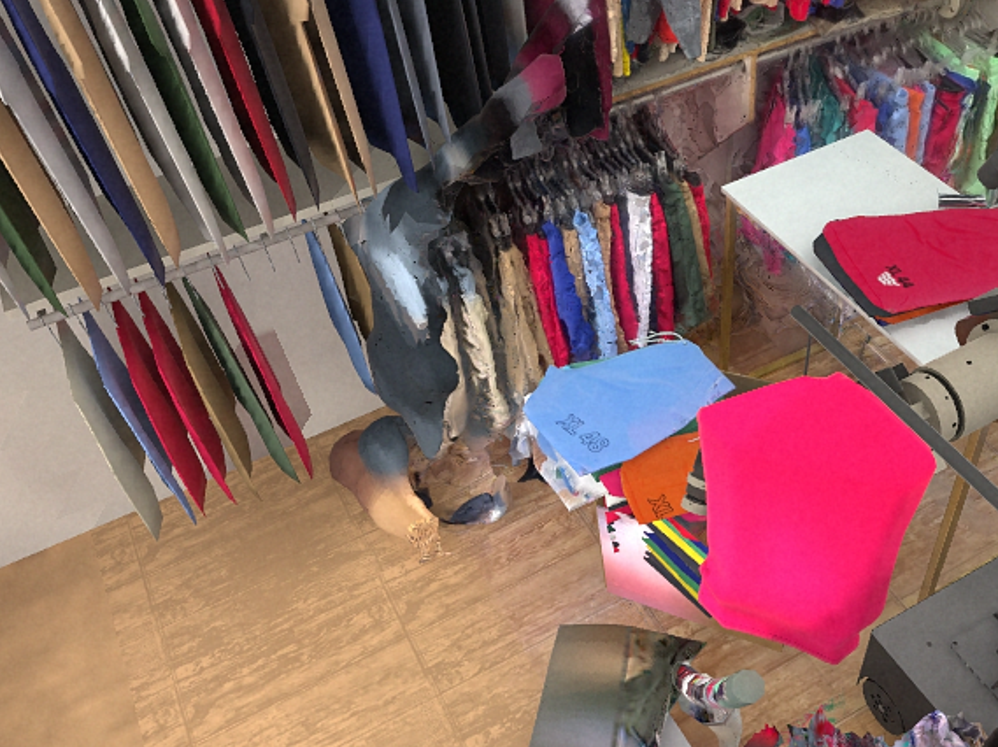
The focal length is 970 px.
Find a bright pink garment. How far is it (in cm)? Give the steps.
Position in the image: (788, 462)
Endpoints: (703, 470), (901, 545)
Apparent size = sqrt((901 - 703)^2 + (545 - 470)^2) = 212 px
True size ≈ 28.1 cm
Depth = focal length * true size / apparent size = 970 * 28.1 / 212 = 128.6 cm
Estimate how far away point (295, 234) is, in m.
2.140
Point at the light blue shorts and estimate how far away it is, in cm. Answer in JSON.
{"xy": [602, 414], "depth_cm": 216.3}
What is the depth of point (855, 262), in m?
2.109
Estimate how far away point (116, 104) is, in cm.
168.1
